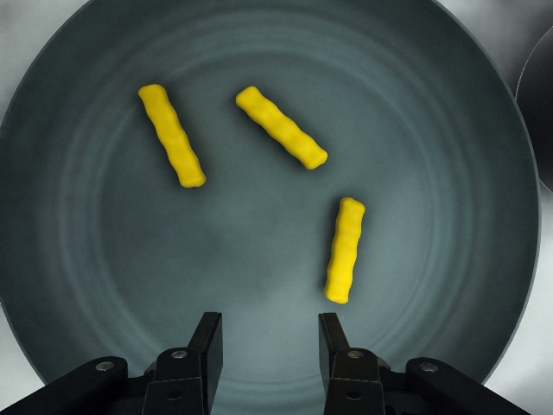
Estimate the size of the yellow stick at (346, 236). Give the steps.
Real size ≈ 5.2 cm
Endpoints: (335, 301), (353, 199)
Apparent size = √((353 − 335)² + (301 − 199)²) = 104 px
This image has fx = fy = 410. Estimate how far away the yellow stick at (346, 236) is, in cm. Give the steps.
Depth = focal length × real size / apparent size = 410 × 5.2 / 104 = 20.5 cm
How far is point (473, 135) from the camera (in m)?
0.20
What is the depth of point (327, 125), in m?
0.21
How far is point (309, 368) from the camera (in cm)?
22.4
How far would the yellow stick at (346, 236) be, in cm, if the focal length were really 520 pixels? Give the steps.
Depth = focal length × real size / apparent size = 520 × 5.2 / 104 = 26.0 cm
